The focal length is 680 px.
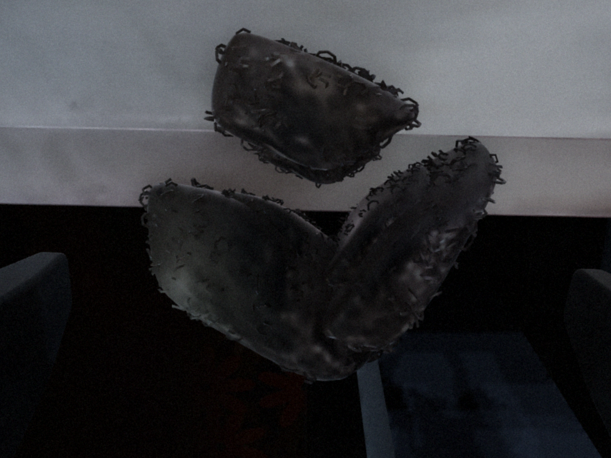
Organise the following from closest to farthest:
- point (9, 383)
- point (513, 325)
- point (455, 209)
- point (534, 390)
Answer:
point (9, 383)
point (455, 209)
point (534, 390)
point (513, 325)

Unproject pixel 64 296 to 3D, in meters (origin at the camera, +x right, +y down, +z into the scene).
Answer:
(-0.040, 0.011, 0.113)

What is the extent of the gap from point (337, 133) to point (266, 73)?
0.020 metres

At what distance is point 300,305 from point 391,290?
0.072 ft

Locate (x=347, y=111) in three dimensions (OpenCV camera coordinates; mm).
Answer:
(9, -25, 145)

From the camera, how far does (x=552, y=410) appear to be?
20.20 inches

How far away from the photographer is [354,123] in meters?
0.146

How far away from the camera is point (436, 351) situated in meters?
0.597

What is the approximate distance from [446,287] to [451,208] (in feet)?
1.943

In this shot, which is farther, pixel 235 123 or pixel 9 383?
pixel 235 123

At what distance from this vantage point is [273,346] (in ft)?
0.539

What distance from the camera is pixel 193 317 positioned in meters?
0.171

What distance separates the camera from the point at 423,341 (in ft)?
2.014

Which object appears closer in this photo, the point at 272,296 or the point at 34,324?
the point at 34,324

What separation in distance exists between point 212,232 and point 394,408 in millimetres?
389

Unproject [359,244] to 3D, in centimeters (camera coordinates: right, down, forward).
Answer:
(1.3, 0.4, 16.2)

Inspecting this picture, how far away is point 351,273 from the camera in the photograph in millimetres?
163

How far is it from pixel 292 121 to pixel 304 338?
0.051 m

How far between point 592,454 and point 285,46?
1.384 ft

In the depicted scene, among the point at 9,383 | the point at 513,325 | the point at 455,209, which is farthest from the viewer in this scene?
the point at 513,325

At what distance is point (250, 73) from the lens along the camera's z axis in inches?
5.78

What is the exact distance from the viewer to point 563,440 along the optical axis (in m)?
0.478

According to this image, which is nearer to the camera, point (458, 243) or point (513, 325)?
point (458, 243)
